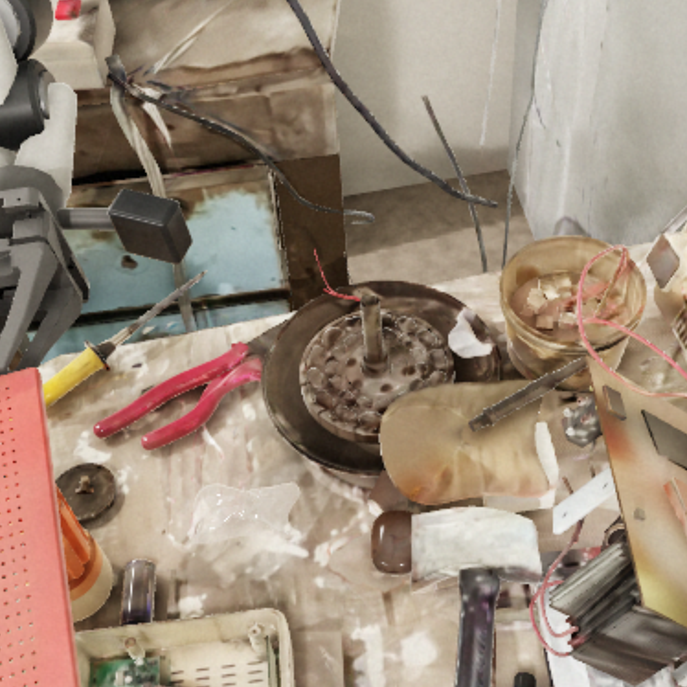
Compare the depth of the circuit board near <658, 583> and the spot at pixel <460, 204>; which is closer to the camera? -> The circuit board near <658, 583>.
If you measured straight from the spot at pixel <588, 533> to the circuit board near <658, 583> with a ruler, what would you get? Roughly is fine. -> 19 centimetres.
Which lies at a shorter distance from the camera: the dark grey cable near <300, 15> or the hammer near <421, 542>? -> The hammer.
For this image, is the clear plastic wrapper near <230, 517> less than 100 centimetres away from the camera? -> Yes.
